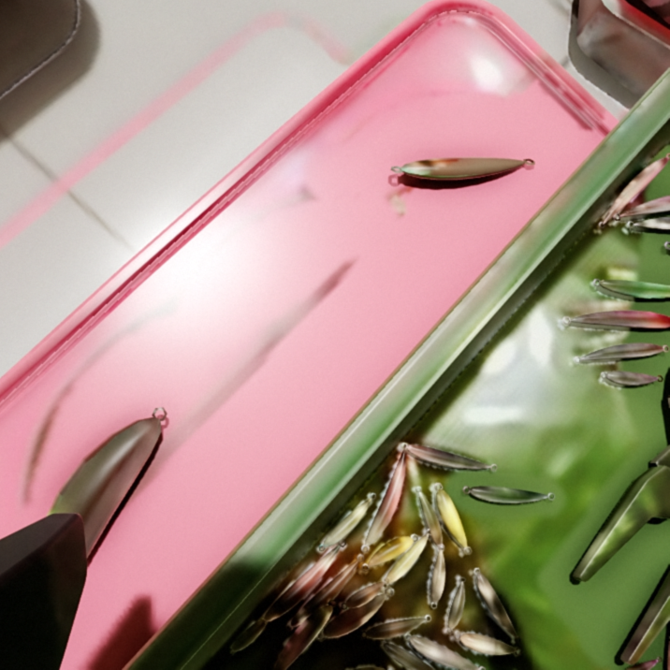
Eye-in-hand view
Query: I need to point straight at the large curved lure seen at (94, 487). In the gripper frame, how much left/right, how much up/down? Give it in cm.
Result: left by 6.4 centimeters; down by 2.7 centimeters
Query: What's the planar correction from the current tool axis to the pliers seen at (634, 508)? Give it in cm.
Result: right by 7.9 centimeters; down by 4.0 centimeters
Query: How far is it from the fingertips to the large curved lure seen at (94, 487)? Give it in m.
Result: 0.102 meters
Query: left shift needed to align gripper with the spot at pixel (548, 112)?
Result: no
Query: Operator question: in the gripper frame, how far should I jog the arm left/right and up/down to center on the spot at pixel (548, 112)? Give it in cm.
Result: right by 6.6 centimeters; up by 6.7 centimeters
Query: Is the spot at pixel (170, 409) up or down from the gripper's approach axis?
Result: down
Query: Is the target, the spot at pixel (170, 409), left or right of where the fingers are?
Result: left
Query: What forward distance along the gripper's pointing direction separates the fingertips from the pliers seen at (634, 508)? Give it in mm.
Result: 88 millimeters
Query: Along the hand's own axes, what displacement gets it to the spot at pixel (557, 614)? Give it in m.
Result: right by 0.058 meters; down by 0.069 meters; forward by 0.082 meters
